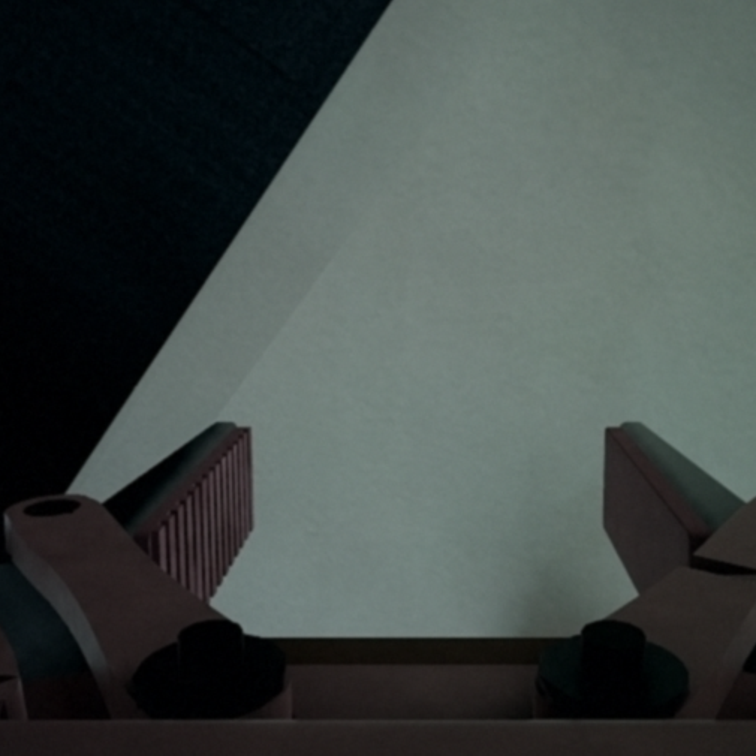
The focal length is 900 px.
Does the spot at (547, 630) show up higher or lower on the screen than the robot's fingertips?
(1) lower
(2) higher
1
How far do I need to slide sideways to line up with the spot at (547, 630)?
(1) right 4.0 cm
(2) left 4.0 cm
1
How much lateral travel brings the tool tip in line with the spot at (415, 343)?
Left 0.5 cm
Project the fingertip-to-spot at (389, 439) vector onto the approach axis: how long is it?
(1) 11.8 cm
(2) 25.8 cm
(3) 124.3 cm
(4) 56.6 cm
1
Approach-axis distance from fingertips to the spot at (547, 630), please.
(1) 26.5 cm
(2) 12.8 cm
2
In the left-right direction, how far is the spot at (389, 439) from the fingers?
Left 1.4 cm
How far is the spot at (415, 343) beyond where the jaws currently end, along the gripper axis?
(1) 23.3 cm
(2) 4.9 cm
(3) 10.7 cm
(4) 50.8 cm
3
